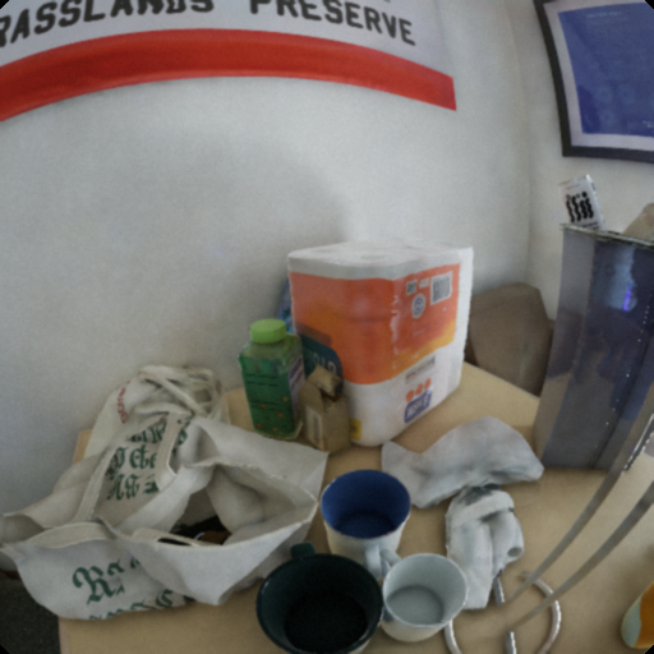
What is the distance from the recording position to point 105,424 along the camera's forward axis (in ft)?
1.51

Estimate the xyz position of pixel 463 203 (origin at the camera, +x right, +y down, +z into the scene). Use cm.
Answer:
(43.1, -39.1, 88.1)

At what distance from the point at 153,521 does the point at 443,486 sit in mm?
349

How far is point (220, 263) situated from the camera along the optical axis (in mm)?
598

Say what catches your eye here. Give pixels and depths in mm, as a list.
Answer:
- white cloth (491, 525): 279 mm
- dark mug (337, 597): 249 mm
- bottle (271, 404): 487 mm
- cream canvas bag (82, 528): 188 mm
- toilet paper pack (340, 296): 418 mm
- metal paper towel holder (604, 549): 99 mm

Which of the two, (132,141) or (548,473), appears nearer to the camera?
(548,473)

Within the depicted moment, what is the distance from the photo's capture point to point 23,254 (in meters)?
0.39

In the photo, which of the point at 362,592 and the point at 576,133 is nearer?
the point at 362,592

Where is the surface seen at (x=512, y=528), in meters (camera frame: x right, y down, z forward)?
(0.214, 0.232, 0.265)

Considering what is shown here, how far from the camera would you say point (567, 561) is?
226 mm

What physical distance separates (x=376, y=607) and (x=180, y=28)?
0.91 meters

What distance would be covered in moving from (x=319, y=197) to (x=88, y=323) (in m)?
0.56

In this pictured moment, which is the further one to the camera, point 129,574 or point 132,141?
point 132,141

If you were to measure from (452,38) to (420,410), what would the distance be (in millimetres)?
1137

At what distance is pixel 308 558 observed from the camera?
0.753 ft

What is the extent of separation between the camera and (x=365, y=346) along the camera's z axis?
1.383 feet

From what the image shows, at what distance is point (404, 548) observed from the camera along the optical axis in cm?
30.6

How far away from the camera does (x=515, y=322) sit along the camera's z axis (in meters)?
0.91
